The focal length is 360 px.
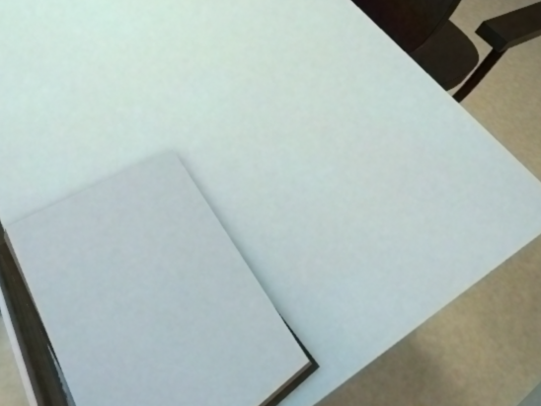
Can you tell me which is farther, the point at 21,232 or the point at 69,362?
the point at 21,232

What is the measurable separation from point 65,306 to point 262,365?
0.671 feet

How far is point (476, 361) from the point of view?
47.04 inches

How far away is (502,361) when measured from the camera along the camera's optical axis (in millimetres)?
1217

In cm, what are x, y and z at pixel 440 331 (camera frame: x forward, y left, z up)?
(121.7, -54.7, -42.3)

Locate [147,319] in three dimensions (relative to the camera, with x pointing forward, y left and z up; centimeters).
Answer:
(34.6, 12.5, -11.8)

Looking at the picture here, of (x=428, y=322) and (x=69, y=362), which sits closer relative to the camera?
(x=69, y=362)

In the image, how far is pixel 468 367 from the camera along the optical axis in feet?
3.859

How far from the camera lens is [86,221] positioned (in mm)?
381

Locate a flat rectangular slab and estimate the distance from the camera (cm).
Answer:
(135, 240), 38.4 cm

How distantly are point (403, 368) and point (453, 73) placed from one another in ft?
2.886

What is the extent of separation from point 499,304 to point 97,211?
4.590 ft

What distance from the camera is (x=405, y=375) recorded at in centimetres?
111.3

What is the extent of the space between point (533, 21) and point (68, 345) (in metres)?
1.088

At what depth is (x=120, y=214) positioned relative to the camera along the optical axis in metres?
0.395

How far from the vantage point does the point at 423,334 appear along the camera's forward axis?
119.6cm

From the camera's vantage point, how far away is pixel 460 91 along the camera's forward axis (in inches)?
40.54

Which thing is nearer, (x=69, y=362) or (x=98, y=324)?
(x=69, y=362)
